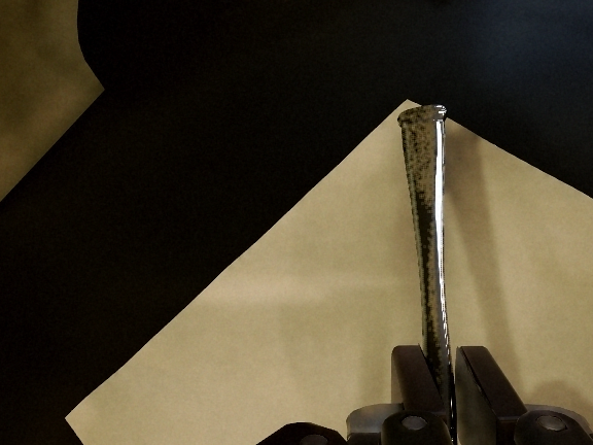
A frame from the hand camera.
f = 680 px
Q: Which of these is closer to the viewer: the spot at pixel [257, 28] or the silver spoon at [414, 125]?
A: the silver spoon at [414, 125]
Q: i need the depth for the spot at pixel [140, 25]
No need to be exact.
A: 14 inches
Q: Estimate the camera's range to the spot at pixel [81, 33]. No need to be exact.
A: 14 inches
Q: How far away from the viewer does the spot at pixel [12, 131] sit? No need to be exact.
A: 12 inches
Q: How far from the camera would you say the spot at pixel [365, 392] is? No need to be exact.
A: 8 inches
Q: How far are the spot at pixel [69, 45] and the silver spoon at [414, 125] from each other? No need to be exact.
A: 7 inches
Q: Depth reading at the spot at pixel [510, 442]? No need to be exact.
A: 5 inches
